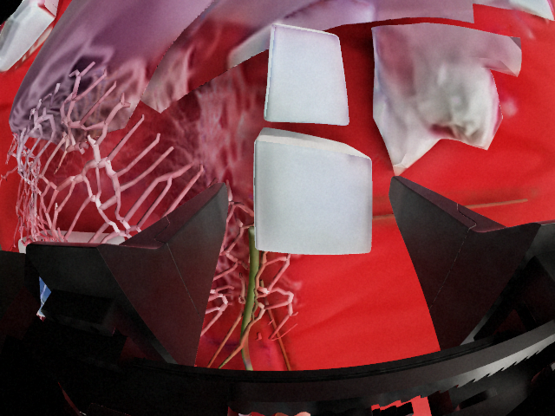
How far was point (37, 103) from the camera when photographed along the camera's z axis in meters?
0.09

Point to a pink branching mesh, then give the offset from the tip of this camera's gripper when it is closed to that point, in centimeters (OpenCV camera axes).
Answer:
[121,104], offset (-8.5, -3.9, -1.1)

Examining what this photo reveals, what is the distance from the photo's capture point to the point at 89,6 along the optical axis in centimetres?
8.7

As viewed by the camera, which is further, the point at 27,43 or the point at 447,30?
the point at 27,43

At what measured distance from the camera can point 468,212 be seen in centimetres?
6.9

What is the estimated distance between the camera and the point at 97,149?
100 mm

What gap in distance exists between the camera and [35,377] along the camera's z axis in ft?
0.03

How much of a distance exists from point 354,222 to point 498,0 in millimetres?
214

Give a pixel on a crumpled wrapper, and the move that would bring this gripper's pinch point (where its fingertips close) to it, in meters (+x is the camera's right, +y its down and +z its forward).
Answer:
(427, 72), offset (0.055, -0.054, -0.015)

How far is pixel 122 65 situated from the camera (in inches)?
3.98

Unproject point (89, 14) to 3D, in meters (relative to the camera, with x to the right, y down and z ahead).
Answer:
(-0.096, -0.099, 0.086)

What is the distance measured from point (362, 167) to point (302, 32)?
59mm

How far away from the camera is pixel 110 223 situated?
0.11 m

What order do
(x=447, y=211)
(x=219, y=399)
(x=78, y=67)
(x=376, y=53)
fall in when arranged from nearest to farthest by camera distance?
(x=219, y=399), (x=447, y=211), (x=78, y=67), (x=376, y=53)

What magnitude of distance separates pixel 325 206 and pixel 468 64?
9.6 cm

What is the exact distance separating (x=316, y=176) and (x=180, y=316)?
0.07 metres

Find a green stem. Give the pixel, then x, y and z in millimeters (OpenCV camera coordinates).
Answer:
(251,297), at (-16, 55, 157)

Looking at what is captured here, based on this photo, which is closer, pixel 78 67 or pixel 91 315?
pixel 91 315

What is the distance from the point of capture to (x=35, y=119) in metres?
0.09

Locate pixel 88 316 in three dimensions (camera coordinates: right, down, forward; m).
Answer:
(-0.040, 0.023, 0.043)
